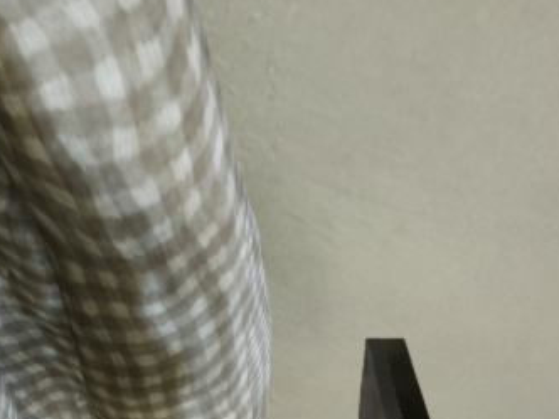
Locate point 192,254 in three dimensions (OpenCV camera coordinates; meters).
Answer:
(-0.018, 0.009, 0.189)

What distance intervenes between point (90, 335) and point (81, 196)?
62mm

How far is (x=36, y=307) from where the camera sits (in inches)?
9.12

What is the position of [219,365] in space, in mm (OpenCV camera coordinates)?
(-14, 37, 215)

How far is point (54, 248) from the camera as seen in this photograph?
19.4 cm

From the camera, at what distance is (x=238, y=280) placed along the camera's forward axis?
201mm

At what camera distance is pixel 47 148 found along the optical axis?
0.165 metres

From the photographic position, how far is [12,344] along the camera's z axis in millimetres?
251

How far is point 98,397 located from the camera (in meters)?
0.252

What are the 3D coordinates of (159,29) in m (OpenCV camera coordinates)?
(-0.021, -0.031, 0.162)

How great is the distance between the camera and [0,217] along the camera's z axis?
0.657 feet

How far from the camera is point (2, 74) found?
155 mm

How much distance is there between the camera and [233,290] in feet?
0.659
